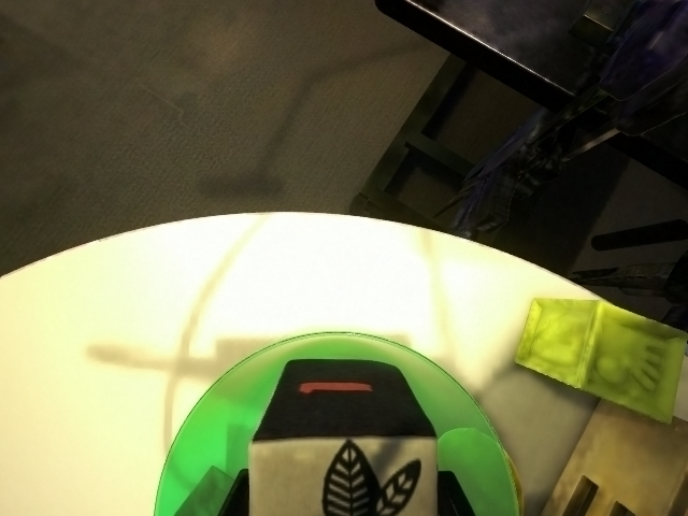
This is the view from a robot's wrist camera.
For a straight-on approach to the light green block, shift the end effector 16.1 centimeters to the right and 5.2 centimeters up.
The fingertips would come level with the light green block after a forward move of 1.4 centimeters.
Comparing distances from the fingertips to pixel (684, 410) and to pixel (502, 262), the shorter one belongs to pixel (502, 262).
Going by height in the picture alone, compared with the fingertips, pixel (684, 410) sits higher.
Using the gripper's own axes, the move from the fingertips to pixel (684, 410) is 26.1 centimeters to the right, 1.0 centimeters down and 5.9 centimeters forward.
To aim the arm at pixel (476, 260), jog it 10.8 centimeters to the right and 10.5 centimeters up.
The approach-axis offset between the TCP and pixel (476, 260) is 7.3 centimeters.
